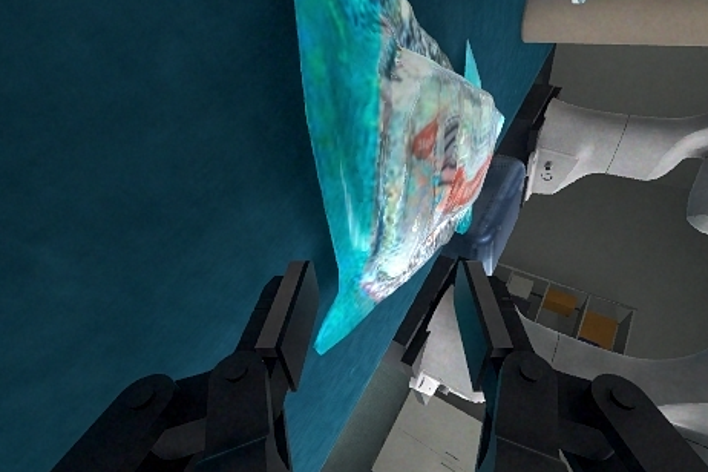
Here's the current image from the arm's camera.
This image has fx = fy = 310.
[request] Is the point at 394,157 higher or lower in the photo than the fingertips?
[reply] The point at 394,157 is higher in the photo.
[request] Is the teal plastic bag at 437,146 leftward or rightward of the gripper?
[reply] Right, no doubt.
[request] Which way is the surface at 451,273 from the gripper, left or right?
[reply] Right, no doubt.
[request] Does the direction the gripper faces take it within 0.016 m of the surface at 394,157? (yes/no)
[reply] no
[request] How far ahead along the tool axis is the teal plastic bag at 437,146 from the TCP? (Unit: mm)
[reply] 70 mm ahead.
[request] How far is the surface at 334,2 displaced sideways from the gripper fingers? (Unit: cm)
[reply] Best guess: 1.8 cm to the left.
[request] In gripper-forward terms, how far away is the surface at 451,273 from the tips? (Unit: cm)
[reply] Approximately 24.2 cm.
